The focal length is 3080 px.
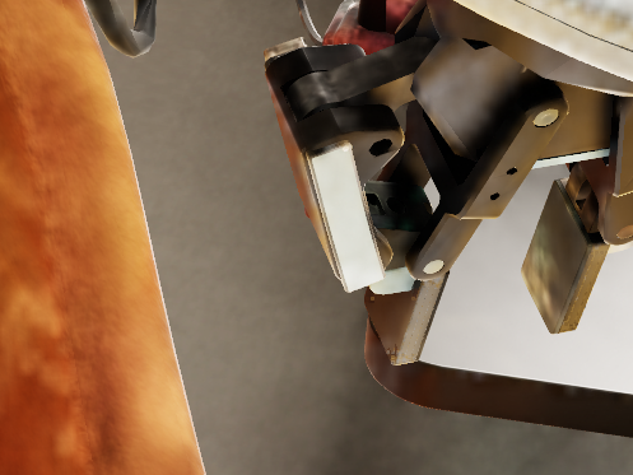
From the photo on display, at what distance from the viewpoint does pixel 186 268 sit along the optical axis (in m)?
2.159

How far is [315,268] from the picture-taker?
2.168 meters

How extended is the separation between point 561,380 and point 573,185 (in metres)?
0.186

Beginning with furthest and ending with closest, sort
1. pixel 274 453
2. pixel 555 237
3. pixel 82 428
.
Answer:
pixel 274 453 > pixel 82 428 > pixel 555 237

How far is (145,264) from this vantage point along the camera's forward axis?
1076 mm

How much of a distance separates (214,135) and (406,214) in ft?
5.153

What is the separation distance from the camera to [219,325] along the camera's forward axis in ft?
6.924

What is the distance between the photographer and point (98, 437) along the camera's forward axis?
104.2cm

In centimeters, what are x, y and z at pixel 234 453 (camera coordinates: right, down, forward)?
(-5.3, 14.1, 200.5)

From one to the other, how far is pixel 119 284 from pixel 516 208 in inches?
5.93

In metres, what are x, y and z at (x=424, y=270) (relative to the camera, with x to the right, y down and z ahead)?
(0.025, 0.008, 0.724)

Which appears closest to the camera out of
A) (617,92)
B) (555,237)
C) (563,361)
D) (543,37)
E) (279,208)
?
(543,37)

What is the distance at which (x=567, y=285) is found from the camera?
761 mm

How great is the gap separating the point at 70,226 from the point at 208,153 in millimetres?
1208

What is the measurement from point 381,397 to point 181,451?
1020 mm

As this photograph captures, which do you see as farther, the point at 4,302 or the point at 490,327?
the point at 4,302

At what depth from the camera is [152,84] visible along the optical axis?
7.666 ft

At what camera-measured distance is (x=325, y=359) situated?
2088mm

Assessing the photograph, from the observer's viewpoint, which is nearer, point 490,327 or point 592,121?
point 592,121

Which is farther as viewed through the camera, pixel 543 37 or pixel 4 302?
pixel 4 302

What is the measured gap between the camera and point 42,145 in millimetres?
1067

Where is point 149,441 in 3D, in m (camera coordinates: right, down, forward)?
(-0.056, 0.069, 1.040)

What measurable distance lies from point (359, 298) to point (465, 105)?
4.802 ft
